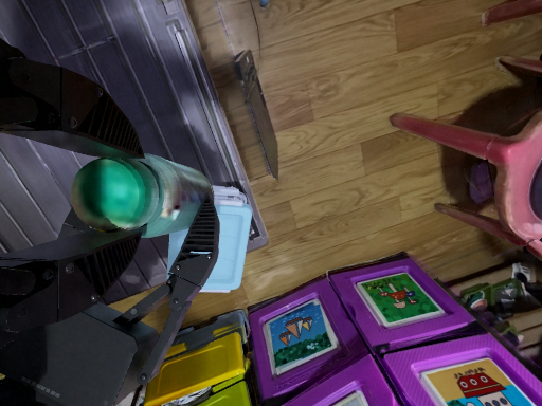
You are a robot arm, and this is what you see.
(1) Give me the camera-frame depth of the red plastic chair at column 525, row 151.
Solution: 75.8 centimetres
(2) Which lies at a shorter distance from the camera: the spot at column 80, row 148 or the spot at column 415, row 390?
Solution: the spot at column 80, row 148
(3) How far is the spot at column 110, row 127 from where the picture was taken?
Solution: 14.3 centimetres
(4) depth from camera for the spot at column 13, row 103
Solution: 9.3 centimetres
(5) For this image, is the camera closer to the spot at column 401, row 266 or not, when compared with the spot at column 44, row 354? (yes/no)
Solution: no
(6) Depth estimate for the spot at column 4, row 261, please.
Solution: 11.1 centimetres
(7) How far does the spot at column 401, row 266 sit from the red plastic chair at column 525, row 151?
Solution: 64.9 centimetres
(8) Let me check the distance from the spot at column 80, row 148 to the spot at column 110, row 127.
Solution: 1.9 centimetres
